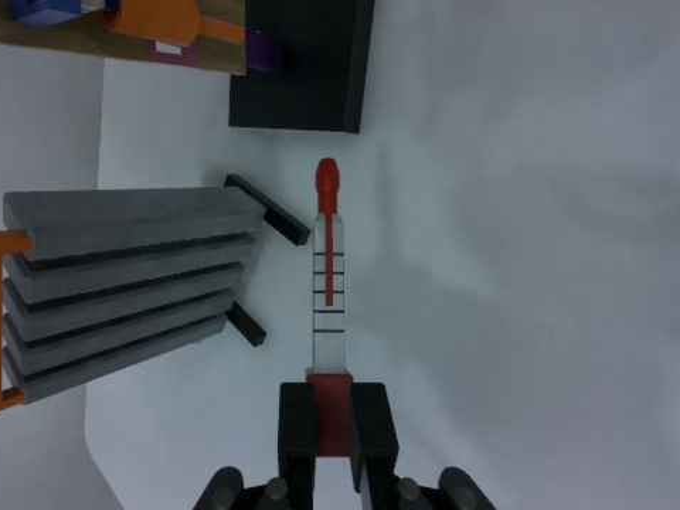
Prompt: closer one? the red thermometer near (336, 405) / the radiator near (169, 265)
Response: For the red thermometer near (336, 405) versus the radiator near (169, 265), closer to the camera is the red thermometer.

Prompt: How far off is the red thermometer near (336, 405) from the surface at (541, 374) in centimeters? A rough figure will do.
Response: Taking depth into account, the surface at (541, 374) and the red thermometer near (336, 405) are 11 cm apart.

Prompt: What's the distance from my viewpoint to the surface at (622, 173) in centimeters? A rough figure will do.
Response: The photo places the surface at (622, 173) at a depth of 15 cm.

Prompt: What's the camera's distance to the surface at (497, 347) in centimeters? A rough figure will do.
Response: The camera's distance to the surface at (497, 347) comes out to 18 cm.

